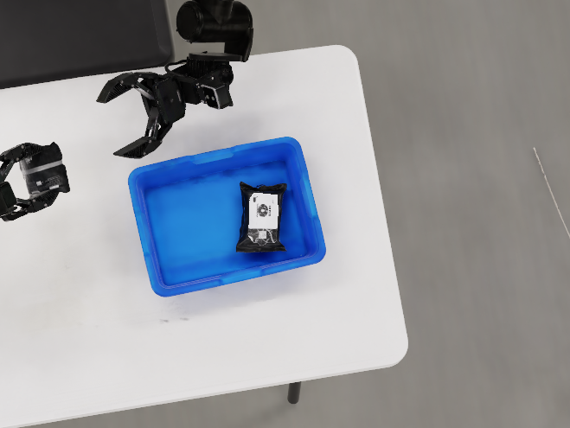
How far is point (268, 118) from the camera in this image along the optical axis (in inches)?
187.08

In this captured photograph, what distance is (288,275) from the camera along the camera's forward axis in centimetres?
470.2

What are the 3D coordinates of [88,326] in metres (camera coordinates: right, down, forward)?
(-0.352, 0.202, 4.659)

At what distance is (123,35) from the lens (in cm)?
527.7

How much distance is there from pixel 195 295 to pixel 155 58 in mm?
761

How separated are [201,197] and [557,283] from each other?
3.572 feet

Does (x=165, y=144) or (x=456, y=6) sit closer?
(x=165, y=144)

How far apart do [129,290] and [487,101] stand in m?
1.201

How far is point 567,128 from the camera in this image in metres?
5.566

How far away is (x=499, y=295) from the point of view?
18.010ft

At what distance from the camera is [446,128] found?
218.40 inches

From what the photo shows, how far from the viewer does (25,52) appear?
525.6 centimetres

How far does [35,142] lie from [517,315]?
1.268 metres

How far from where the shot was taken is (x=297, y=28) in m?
5.564

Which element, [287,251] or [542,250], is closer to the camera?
[287,251]

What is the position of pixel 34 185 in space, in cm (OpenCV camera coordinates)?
(-43.1, -4.9, 446.4)

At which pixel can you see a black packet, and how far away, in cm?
(51, 172), 442.9 cm
